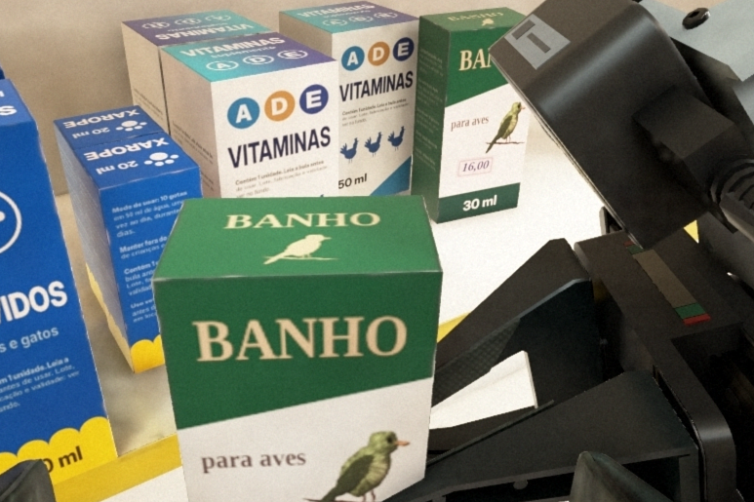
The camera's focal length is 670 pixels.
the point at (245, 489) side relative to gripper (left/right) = left
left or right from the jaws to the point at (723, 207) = right
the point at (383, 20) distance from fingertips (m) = 0.283
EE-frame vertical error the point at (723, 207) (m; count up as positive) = 0.040
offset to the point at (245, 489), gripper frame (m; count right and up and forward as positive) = (-0.016, -0.035, 0.036)
